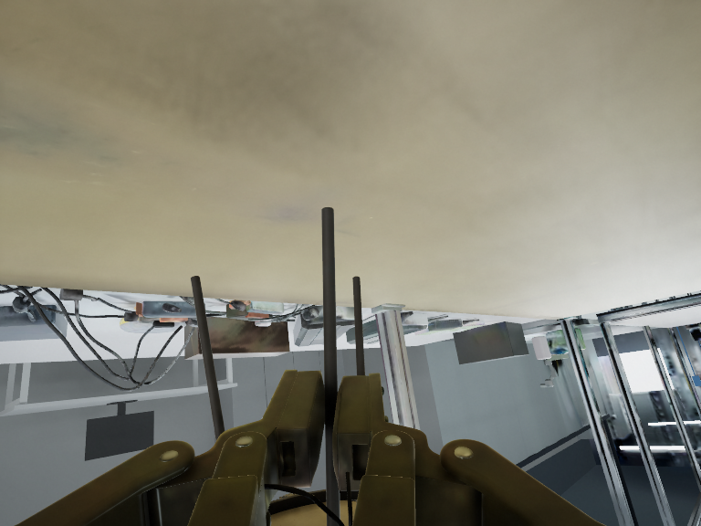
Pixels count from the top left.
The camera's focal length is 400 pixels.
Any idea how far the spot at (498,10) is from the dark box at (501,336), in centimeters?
Best guess: 160.3 centimeters.
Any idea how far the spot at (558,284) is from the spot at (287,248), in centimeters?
Best guess: 73.0 centimeters.
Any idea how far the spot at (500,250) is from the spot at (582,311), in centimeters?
Best guess: 123.2 centimeters.
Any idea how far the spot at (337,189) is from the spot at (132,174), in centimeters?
Best guess: 15.6 centimeters.
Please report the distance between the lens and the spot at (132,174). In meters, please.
Maybe 0.286 meters.
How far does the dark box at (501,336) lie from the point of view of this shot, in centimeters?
It's roughly 164.3 centimeters from the lens.
